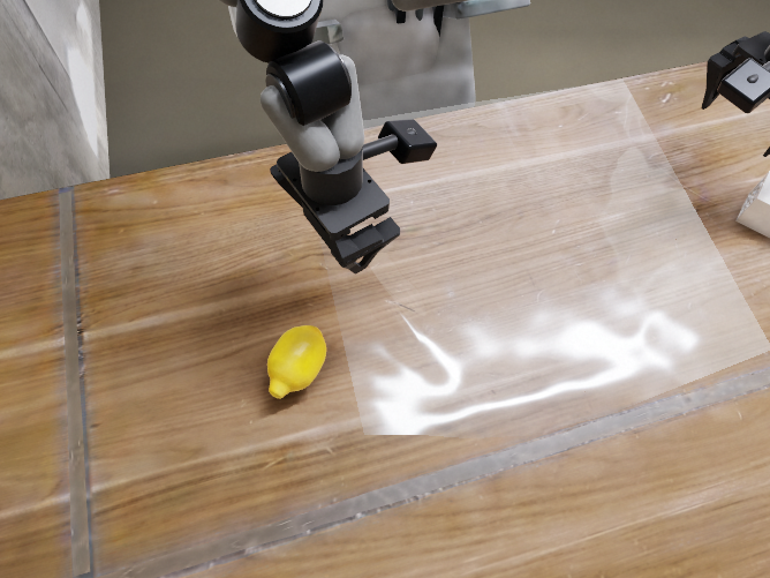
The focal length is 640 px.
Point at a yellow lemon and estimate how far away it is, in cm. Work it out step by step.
Pixel: (295, 374)
Opposite edges: (296, 326), (296, 390)
Size in the image = 390 − 326 = 64 px
Physical size ≈ 6.8 cm
Distance = focal length × physical size / size in the image = 640 × 6.8 / 64 = 68.0 cm
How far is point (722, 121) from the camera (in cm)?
92.8
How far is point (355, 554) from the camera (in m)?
0.632
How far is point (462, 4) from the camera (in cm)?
105.2
